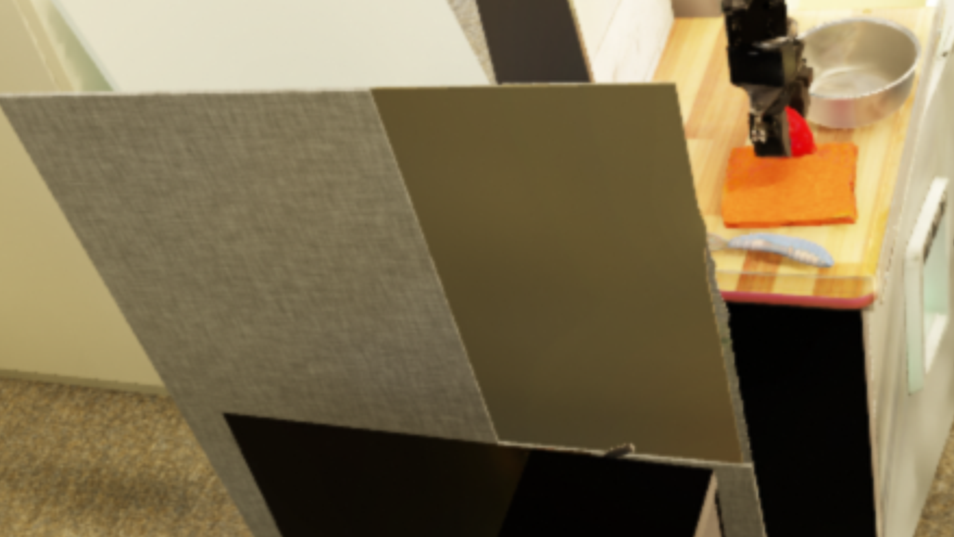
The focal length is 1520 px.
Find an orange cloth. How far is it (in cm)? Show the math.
Location: (770, 188)
Edge pixels: (721, 188), (855, 182)
Span in pixels = √((855 − 721)² + (188 − 182)²) = 134 px
Real span ≈ 10.7 cm
Depth = focal length × real span ÷ span in pixels = 1520 × 10.7 ÷ 134 = 121.4 cm
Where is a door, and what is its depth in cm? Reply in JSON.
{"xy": [935, 327], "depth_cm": 148.5}
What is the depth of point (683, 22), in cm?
149.6
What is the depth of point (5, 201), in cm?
190.4
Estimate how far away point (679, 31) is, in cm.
148.8
